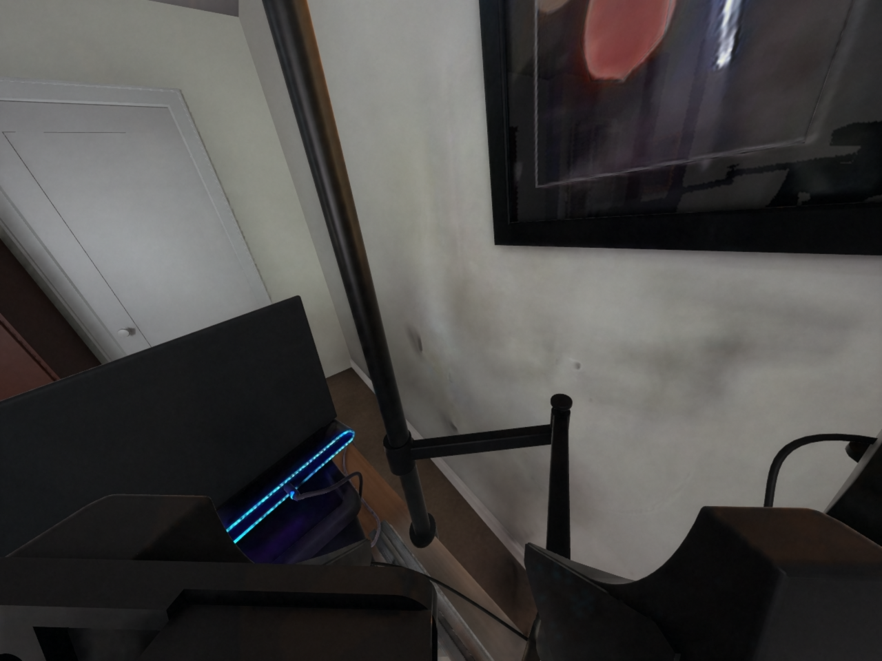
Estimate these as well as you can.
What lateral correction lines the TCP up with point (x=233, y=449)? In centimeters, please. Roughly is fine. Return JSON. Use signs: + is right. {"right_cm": -27}
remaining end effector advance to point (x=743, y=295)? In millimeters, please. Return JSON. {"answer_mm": 225}
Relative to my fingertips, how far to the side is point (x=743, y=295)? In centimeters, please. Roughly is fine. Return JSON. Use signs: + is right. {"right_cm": 36}
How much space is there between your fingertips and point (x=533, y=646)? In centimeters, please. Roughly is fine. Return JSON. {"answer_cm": 34}
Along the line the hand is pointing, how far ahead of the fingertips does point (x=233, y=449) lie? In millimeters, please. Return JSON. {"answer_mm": 189}
